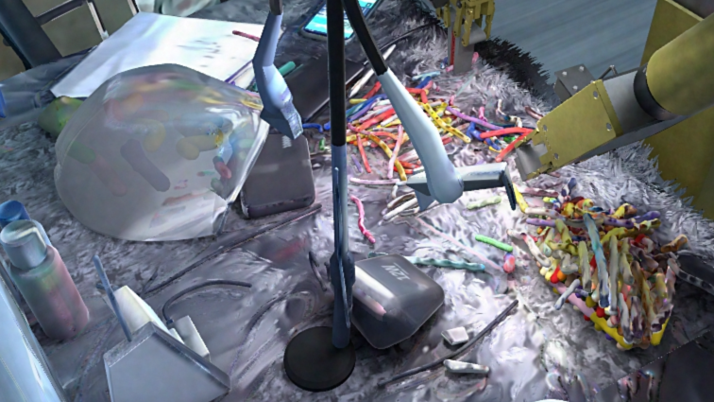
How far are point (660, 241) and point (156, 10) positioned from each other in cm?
76.9

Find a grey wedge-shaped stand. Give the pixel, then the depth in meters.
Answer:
[139, 378], 0.590 meters

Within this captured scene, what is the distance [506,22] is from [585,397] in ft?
5.893

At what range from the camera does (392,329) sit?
660 mm

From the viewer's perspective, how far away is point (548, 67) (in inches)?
83.58

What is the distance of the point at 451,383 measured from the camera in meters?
0.670

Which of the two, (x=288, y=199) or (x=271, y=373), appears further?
(x=288, y=199)

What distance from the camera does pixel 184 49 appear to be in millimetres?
1014

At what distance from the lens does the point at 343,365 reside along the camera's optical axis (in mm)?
675

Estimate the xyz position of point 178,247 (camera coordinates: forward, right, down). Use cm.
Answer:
(79.2, -18.1, 4.7)

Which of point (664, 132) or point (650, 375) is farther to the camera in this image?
point (664, 132)

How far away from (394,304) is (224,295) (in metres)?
0.185

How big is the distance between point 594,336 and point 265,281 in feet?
1.031

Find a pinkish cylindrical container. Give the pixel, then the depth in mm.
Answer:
[33, 265], 650 mm

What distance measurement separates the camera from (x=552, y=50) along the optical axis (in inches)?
85.76

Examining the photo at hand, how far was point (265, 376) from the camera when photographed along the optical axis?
0.684m

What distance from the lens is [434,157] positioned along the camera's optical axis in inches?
19.69

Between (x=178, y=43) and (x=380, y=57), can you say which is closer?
(x=380, y=57)

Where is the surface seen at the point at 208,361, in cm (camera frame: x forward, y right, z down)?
(64.8, -12.3, 13.3)
